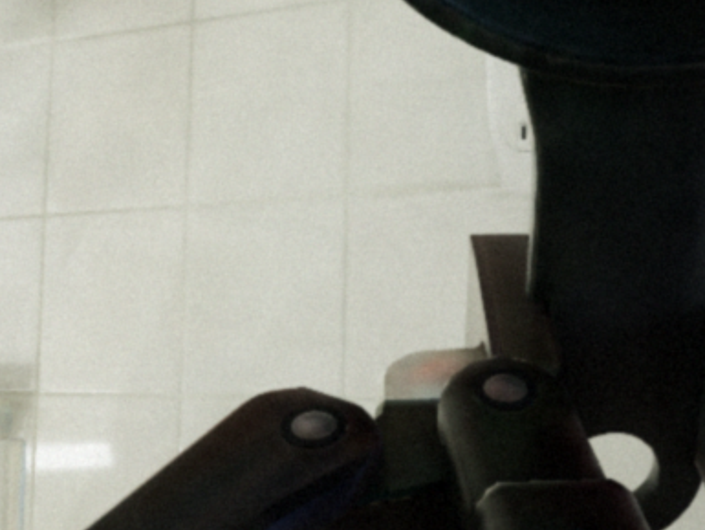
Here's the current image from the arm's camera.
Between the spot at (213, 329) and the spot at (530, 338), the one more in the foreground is the spot at (530, 338).
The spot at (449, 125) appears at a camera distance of 0.732 metres.
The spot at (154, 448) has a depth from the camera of 0.813 metres.
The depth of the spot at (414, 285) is 0.734 metres.
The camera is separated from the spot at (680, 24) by 0.149 metres.
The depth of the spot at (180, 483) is 0.115 metres.
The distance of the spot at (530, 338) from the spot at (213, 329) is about 0.662 metres.
